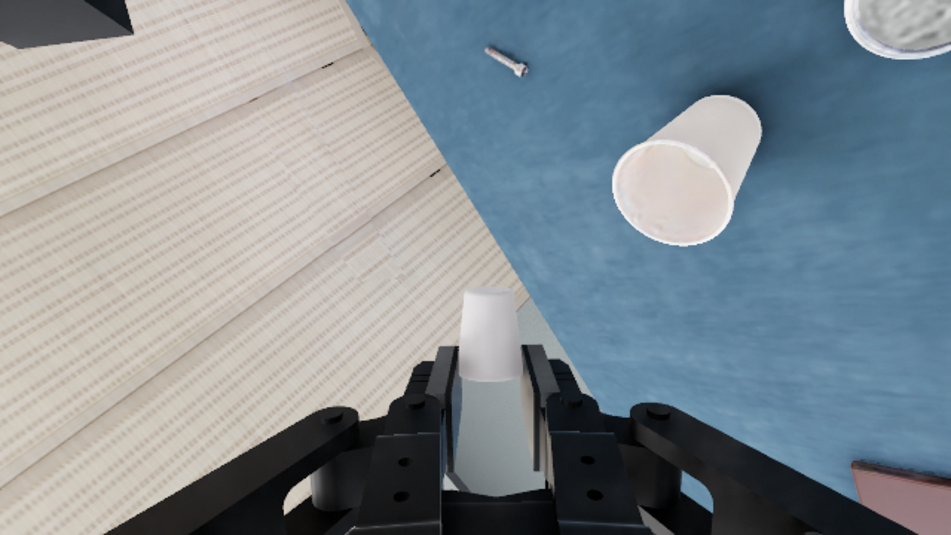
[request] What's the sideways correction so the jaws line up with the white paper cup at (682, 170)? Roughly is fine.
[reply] Right 14 centimetres
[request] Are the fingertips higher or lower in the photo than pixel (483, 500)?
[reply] Higher
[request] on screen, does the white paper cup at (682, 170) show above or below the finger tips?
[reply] Above
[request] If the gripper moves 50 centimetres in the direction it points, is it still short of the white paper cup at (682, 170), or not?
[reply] No
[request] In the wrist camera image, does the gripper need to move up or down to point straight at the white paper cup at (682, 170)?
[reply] Up
